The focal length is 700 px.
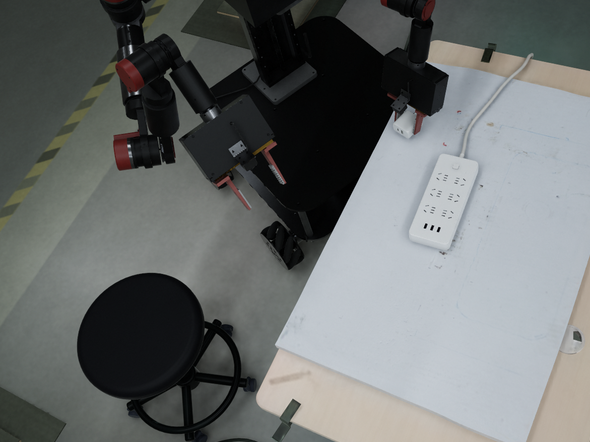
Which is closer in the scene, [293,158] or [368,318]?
[368,318]

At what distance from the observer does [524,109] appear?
157.5 cm

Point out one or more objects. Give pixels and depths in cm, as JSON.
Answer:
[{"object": "white power strip cord", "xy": [463, 150], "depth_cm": 153.1}, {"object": "stool", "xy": [123, 337], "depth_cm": 170.3}, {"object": "white usb wall charger", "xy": [399, 125], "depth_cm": 157.6}]

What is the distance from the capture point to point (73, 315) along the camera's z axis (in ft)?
7.513

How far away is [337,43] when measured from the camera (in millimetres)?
2227

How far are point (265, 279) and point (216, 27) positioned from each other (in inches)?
45.93

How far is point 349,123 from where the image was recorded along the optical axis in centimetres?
205.8

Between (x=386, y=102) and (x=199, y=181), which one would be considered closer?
(x=386, y=102)

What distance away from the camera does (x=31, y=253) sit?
2.449 meters

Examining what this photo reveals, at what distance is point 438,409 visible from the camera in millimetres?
1282

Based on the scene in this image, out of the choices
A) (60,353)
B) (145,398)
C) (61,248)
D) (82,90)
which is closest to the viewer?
(145,398)

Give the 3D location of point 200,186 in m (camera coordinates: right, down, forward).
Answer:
(-0.330, -0.123, 2.452)

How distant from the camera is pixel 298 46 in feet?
6.860

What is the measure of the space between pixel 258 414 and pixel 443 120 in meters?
0.987

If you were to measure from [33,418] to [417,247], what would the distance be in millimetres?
1362

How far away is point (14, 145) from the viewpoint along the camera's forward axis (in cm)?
272.8

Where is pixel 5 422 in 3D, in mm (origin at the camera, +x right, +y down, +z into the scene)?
(-882, 614, 2143)

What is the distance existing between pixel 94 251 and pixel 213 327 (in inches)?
23.82
